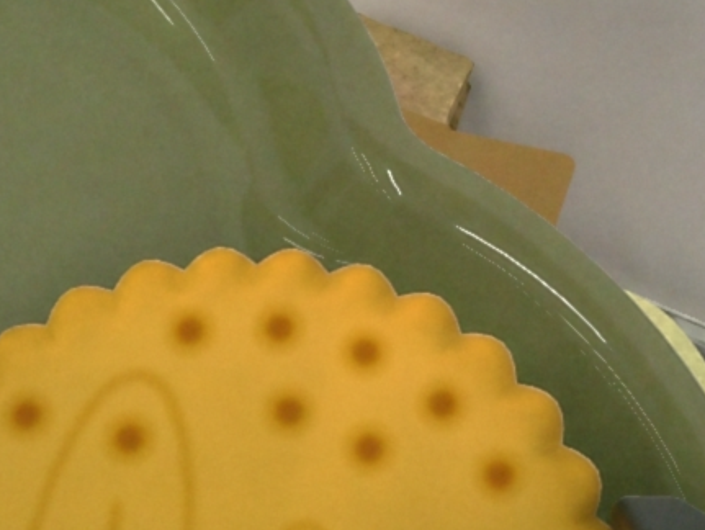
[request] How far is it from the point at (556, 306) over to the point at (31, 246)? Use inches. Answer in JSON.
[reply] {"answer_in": 2.4}
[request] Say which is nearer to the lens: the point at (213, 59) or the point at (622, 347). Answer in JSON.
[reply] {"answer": "point at (622, 347)"}
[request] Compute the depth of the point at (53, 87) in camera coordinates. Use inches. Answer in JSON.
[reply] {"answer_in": 6.7}
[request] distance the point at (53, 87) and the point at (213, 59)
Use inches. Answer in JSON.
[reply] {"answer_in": 0.8}
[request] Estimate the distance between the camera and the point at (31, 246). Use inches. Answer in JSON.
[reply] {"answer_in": 6.2}
